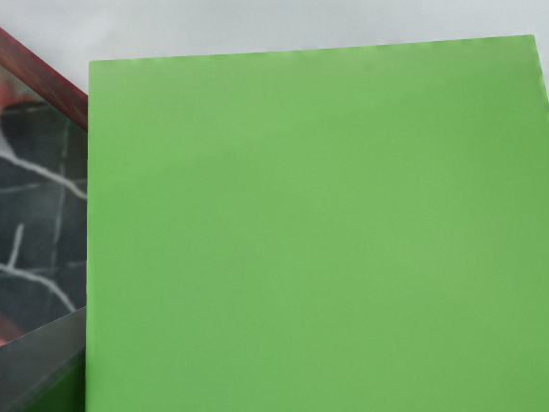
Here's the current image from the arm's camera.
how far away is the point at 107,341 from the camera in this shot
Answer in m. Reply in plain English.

The range from the camera to the point at 107,341 is 0.077 m.

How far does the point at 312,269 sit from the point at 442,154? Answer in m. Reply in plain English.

A straight line from the point at 442,154 to the point at 312,269 would be 0.023 m long.

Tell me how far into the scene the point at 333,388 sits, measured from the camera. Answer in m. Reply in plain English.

The point at 333,388 has a depth from the camera of 0.076 m.

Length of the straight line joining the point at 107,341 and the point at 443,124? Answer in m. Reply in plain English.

The real-world distance between the point at 107,341 and the point at 443,124 is approximately 0.050 m.

